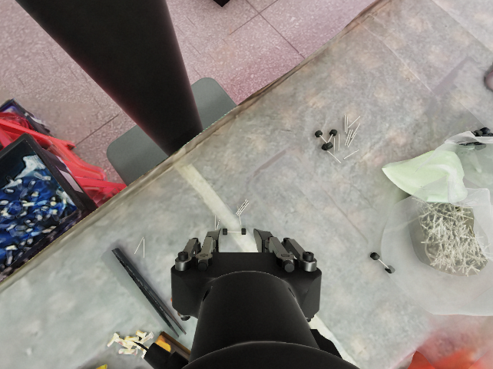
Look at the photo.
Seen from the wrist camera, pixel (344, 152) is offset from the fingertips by 5.8 inches to the right.
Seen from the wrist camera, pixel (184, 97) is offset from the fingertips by 3.4 inches to the left.
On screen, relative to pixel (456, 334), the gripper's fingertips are higher.
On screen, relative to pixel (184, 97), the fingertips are lower.
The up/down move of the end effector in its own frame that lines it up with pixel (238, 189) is 1.9 inches up.
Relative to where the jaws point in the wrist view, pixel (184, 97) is 7.8 inches up.
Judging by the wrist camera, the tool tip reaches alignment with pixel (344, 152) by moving up.
